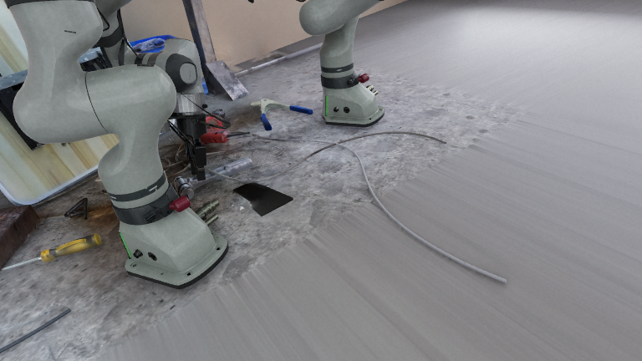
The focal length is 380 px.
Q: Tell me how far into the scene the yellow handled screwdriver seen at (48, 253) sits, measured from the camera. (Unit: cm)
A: 85.9
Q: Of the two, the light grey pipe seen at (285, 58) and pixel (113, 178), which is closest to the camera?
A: pixel (113, 178)
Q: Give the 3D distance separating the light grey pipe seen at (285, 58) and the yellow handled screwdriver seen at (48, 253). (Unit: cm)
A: 151.9
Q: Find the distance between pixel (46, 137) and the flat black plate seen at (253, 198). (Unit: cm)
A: 46.9
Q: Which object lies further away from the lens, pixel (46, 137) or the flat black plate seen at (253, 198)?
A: flat black plate seen at (253, 198)
